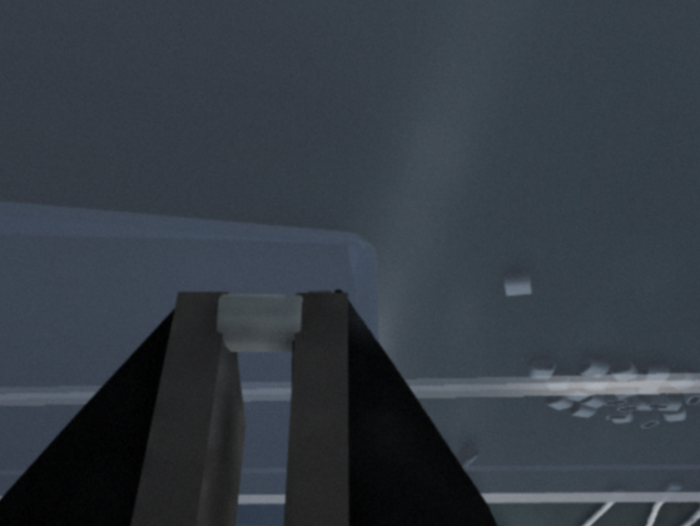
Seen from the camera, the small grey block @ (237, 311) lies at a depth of 97 millimeters.
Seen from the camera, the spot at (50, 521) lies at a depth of 83 millimeters.
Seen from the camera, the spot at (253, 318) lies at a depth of 96 millimeters.
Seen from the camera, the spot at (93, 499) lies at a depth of 84 millimeters.
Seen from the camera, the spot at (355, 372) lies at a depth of 94 millimeters.
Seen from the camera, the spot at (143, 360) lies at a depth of 96 millimeters.
